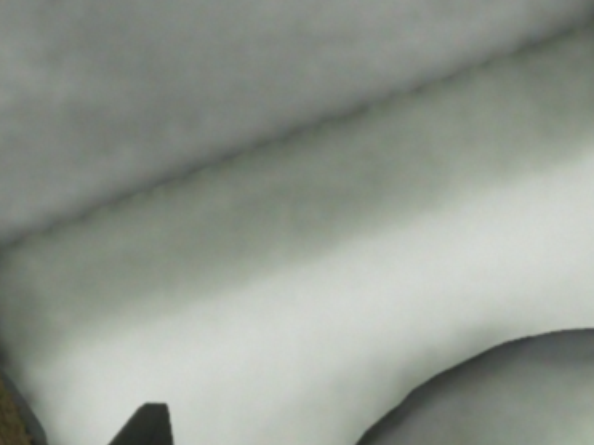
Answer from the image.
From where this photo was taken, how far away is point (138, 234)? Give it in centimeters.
39.0 cm
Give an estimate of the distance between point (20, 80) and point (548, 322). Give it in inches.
6.8 in
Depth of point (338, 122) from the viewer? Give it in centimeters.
39.1 cm
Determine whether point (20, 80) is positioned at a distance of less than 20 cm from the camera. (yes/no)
no
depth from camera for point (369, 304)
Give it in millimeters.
358 mm
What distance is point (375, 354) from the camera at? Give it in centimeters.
35.0 cm
